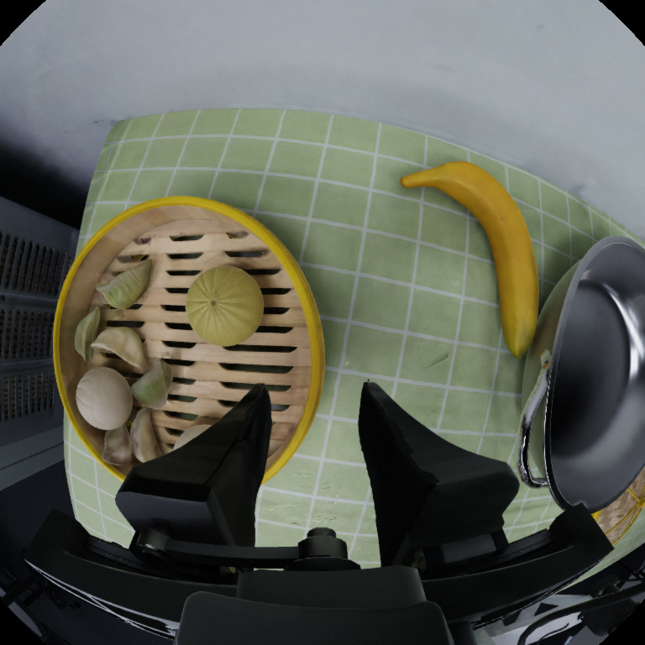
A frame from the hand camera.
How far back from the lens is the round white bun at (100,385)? about 16.7 centimetres
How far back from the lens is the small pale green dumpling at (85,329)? about 18.0 centimetres
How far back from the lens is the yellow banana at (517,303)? about 20.2 centimetres
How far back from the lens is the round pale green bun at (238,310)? about 16.8 centimetres
